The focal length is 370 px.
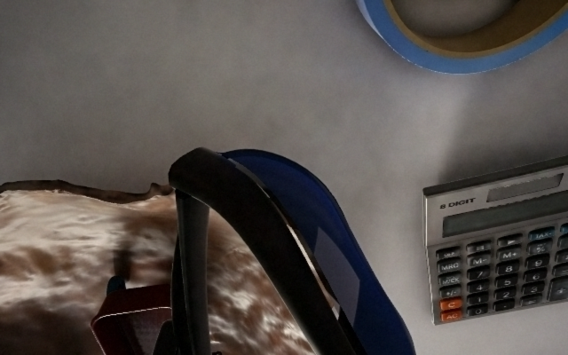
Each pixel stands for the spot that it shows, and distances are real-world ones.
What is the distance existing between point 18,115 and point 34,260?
7.7cm

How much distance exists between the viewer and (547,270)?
9.39 inches

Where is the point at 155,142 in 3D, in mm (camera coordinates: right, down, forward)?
(-69, -19, 201)

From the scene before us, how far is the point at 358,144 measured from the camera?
0.204 metres

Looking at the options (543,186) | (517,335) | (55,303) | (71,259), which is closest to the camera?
(543,186)

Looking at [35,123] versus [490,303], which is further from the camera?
[490,303]

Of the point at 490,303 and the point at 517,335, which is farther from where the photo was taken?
the point at 517,335

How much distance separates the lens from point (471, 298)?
0.254 meters

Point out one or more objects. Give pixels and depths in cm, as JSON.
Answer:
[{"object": "glasses", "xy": [214, 184], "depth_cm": 6.1}]

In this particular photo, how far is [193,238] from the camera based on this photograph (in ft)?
0.246

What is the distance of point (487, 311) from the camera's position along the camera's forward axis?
0.865 ft

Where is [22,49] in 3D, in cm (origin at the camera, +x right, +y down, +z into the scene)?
(-12.1, -5.9, 17.3)

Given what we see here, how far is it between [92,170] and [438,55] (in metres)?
0.186

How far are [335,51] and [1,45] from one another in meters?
0.154

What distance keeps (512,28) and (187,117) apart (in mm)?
153

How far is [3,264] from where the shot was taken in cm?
19.5

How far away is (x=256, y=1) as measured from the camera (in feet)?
0.536

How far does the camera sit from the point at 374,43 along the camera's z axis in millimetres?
174
